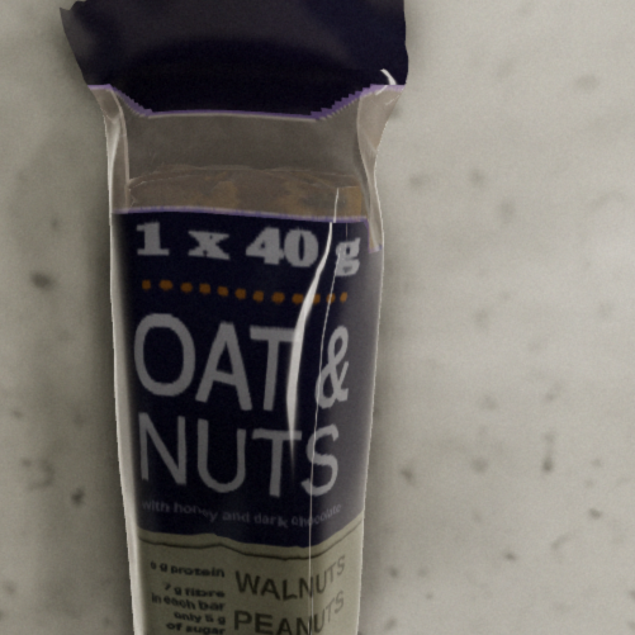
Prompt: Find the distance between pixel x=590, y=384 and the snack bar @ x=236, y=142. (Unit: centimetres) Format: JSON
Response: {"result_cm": 6.2}

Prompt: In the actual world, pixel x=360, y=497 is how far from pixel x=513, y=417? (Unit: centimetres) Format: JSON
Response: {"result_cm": 2.6}

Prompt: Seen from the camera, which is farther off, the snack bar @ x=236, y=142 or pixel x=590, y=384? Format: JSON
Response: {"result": "pixel x=590, y=384"}

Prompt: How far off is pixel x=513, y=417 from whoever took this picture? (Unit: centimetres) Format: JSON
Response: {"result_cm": 13.8}

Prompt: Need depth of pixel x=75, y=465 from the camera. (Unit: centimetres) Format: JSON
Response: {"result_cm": 14.2}

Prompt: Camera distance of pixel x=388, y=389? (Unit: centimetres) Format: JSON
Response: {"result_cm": 13.7}

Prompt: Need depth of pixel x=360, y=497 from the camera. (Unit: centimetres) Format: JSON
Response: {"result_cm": 13.1}

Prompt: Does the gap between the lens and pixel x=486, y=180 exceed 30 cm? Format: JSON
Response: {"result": false}

